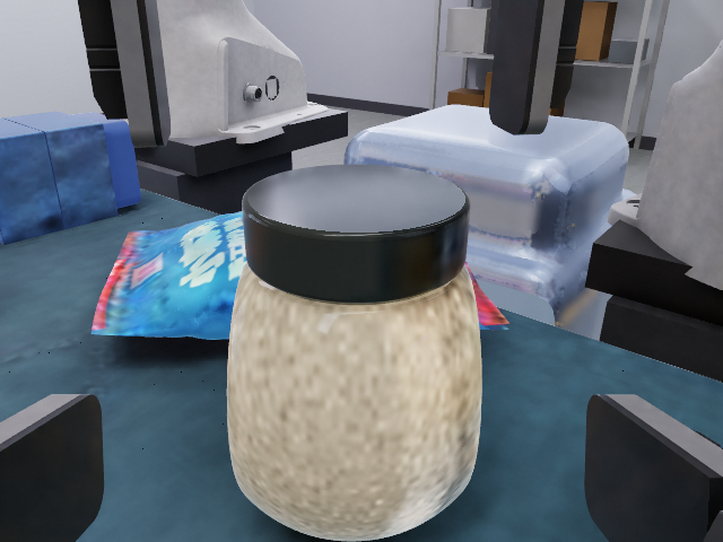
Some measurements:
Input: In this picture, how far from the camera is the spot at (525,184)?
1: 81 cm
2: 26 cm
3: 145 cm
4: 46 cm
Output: 4
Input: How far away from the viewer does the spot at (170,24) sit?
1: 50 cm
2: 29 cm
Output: 1
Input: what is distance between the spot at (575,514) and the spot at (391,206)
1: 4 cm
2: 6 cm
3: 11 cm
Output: 3
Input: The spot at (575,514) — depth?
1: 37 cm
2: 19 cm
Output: 2
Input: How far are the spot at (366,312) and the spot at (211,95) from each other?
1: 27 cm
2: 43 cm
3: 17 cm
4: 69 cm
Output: 2
